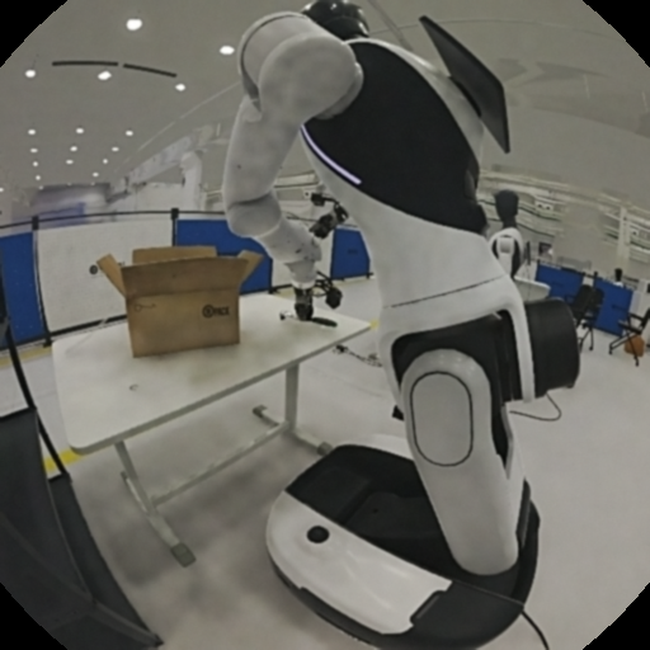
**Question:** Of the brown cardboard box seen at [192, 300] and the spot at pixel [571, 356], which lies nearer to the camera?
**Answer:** the spot at pixel [571, 356]

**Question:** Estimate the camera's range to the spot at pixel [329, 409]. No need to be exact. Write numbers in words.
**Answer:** one hundred fifty-seven centimetres

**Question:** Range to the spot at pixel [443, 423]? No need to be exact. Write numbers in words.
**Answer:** thirty-seven centimetres

